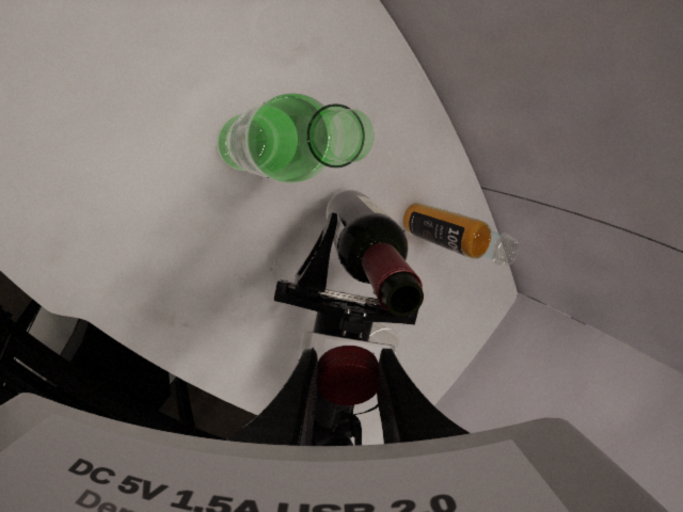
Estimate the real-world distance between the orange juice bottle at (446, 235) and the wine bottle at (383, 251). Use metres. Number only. 0.219
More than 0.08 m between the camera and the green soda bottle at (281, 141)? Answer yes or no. Yes.
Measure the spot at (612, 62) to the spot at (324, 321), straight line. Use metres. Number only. 0.398
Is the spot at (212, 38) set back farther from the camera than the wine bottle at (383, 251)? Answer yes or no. Yes.
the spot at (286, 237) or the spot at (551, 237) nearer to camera spot at (286, 237)
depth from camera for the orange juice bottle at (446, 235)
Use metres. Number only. 0.414
